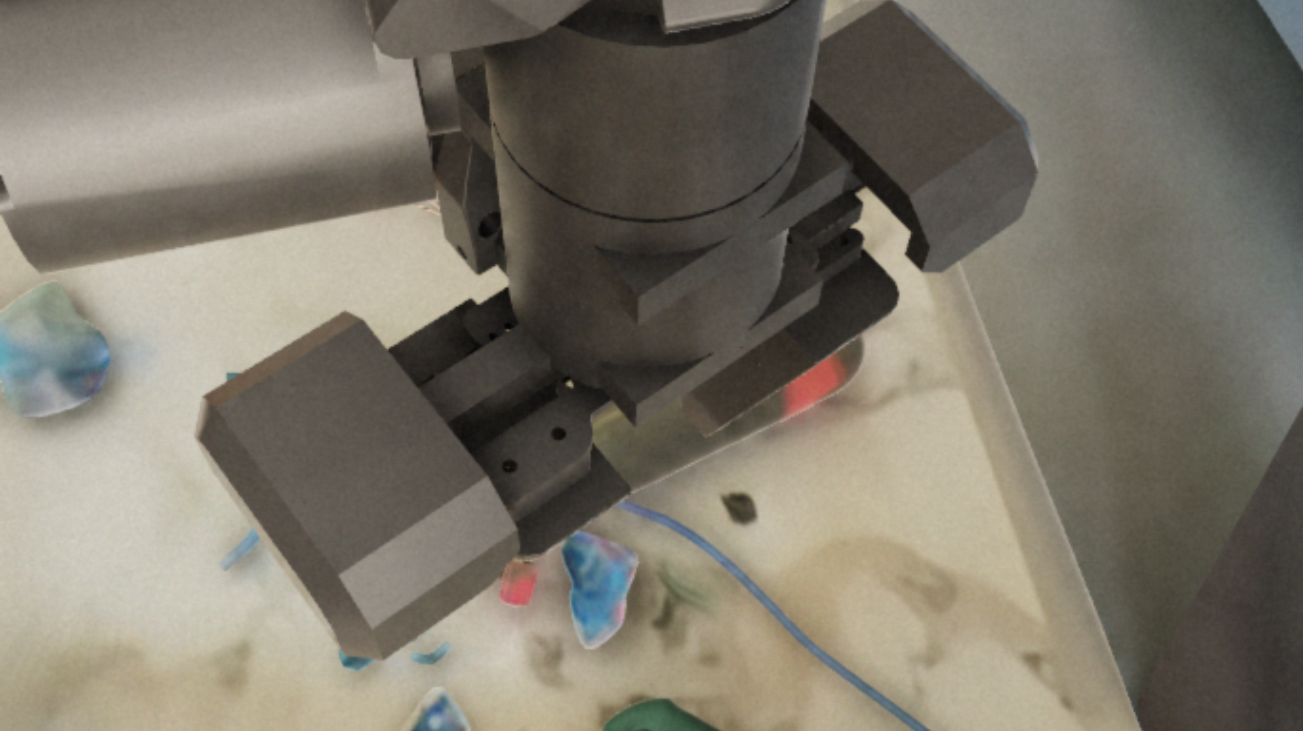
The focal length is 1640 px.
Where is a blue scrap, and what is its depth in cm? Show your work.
Position in the image: (591, 610)
Edges: (569, 592), (632, 581)
Size in the image = sqrt((632 - 569)**2 + (592 - 581)**2) = 64 px
Physical size ~ 2.0 cm
Depth = focal length * physical size / size in the image = 1640 * 2.0 / 64 = 51.2 cm
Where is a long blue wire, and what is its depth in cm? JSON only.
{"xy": [900, 716], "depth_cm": 49.2}
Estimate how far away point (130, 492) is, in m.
0.54
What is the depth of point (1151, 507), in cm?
104.0
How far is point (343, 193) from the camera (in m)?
0.25
